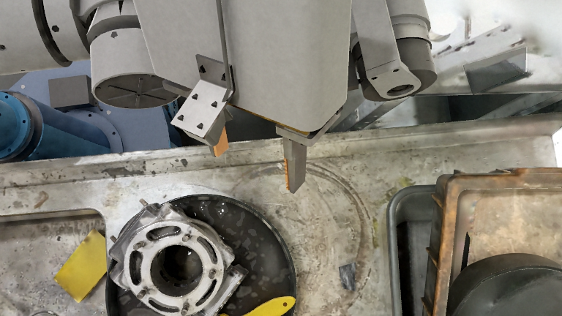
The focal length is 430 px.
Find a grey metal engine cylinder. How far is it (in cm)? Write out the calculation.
Location: (188, 298)
Edge pixels: (123, 226), (227, 299)
Apparent size = sqrt((227 - 123)**2 + (299 - 226)**2) = 127 px
Physical size ~ 17.2 cm
Distance = focal length * physical size / apparent size = 430 * 17.2 / 127 = 58.2 cm
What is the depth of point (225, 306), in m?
0.654
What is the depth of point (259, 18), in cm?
21.7
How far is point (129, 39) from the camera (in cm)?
39.2
